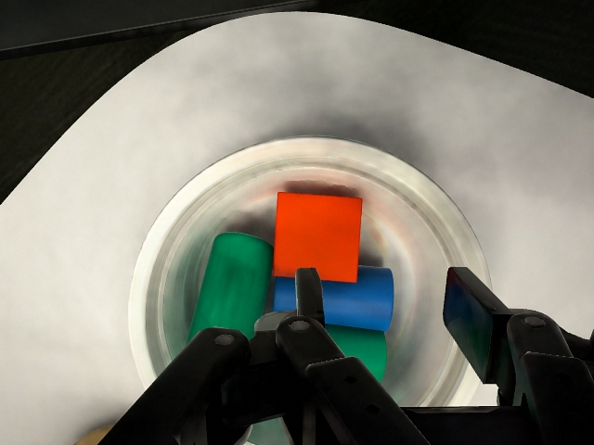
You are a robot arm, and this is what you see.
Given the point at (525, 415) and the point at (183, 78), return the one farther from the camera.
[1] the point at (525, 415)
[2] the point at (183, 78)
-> [2]
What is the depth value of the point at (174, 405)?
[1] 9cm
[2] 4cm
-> [1]
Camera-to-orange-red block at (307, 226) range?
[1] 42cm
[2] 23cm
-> [2]
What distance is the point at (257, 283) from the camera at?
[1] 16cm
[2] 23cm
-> [2]
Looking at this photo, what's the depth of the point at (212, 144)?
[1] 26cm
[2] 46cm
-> [1]
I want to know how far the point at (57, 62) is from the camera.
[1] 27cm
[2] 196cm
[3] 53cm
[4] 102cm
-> [4]
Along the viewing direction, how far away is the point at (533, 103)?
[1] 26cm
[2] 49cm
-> [1]
